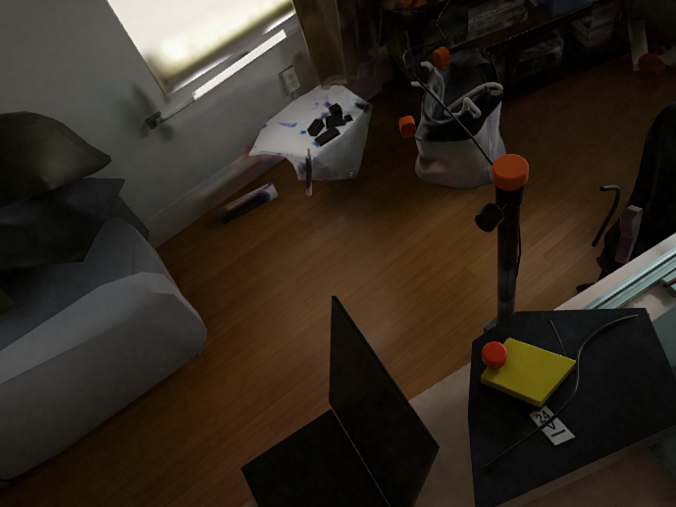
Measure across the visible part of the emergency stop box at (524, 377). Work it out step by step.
True size ~ 12.7 cm
Edges: (482, 359), (556, 392)
Size in pixels = sqrt((556 - 482)**2 + (392 - 359)**2) = 81 px
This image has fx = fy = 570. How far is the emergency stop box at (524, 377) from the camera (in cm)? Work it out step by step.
Distance from the camera = focal length * true size / size in pixels = 570 * 12.7 / 81 = 89.4 cm
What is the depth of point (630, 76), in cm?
245.9
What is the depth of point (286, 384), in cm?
198.5
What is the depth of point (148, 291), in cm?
173.2
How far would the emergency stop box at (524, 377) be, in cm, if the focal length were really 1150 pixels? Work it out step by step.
Distance from the camera = focal length * true size / size in pixels = 1150 * 12.7 / 81 = 180.3 cm
